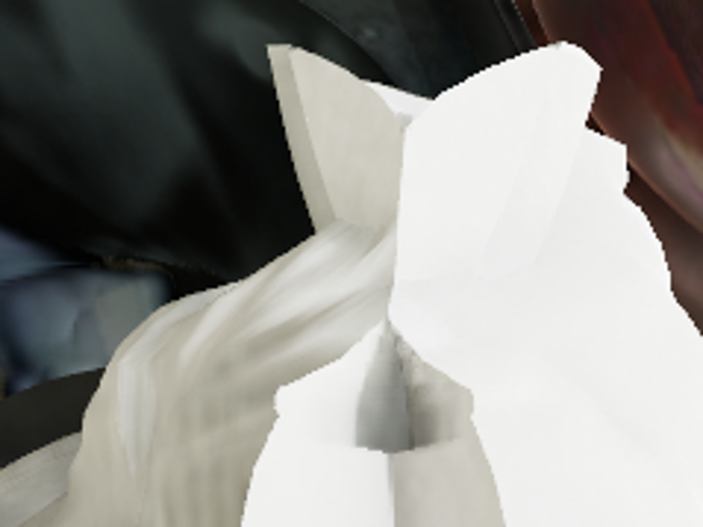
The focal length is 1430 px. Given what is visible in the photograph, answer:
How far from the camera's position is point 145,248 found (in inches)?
9.62

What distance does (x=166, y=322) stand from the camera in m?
0.096

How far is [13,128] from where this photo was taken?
0.750ft

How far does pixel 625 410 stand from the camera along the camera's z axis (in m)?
0.081

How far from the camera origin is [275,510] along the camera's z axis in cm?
7.3

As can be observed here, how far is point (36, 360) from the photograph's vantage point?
0.832 feet

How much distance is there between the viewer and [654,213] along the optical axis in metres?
0.253
